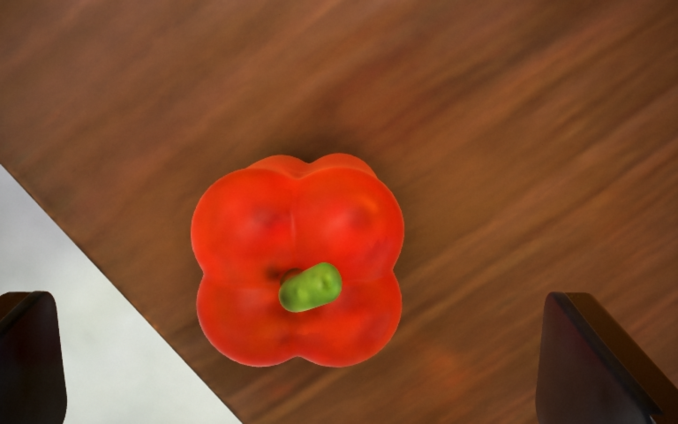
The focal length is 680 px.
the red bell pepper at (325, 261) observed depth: 14 cm
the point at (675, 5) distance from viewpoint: 18 cm
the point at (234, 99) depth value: 18 cm
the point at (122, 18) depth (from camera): 18 cm
